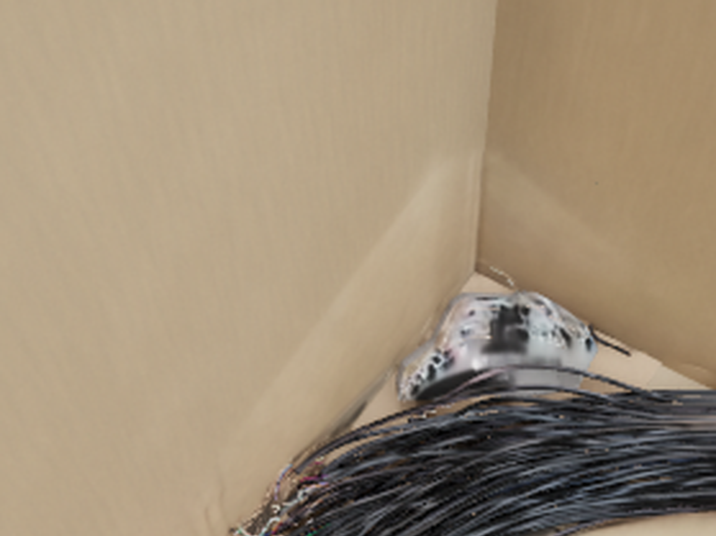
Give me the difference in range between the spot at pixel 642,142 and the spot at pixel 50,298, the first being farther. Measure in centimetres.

In this image, the spot at pixel 642,142 is behind the spot at pixel 50,298 by roughly 29.2 cm.

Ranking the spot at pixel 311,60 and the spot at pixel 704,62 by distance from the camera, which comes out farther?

Ranking the spot at pixel 311,60 and the spot at pixel 704,62 by depth, the farther comes out as the spot at pixel 704,62.

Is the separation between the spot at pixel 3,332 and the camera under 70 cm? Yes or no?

Yes

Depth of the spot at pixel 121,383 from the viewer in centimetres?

The spot at pixel 121,383 sits 55.0 cm from the camera.

